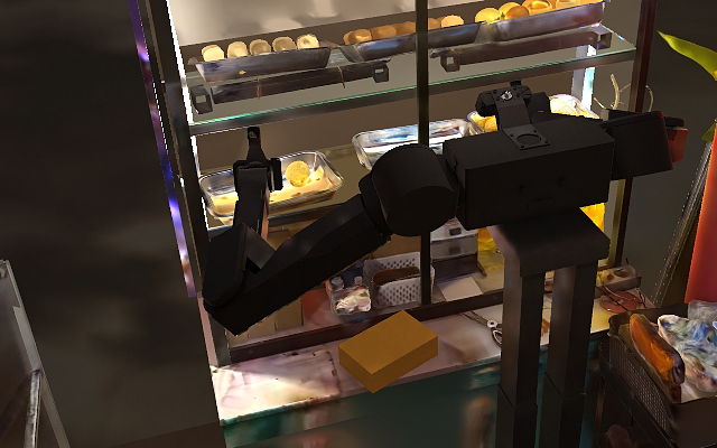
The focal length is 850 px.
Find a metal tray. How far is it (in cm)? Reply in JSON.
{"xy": [555, 22], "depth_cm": 183.3}
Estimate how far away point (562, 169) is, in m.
1.385
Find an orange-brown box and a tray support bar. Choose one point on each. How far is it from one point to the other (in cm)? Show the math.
Orange-brown box: at (382, 355), depth ≈ 190.2 cm
Tray support bar: at (292, 81), depth ≈ 175.6 cm
Offset across the image ≈ 61.9 cm
Depth offset = 190.2 - 175.6 = 14.6 cm
Total distance = √(offset across the image² + depth offset²) = √(61.9² + 14.6²) = 63.6 cm
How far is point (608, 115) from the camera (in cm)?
176.1
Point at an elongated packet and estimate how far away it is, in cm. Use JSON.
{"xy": [644, 334], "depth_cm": 178.0}
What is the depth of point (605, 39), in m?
1.900
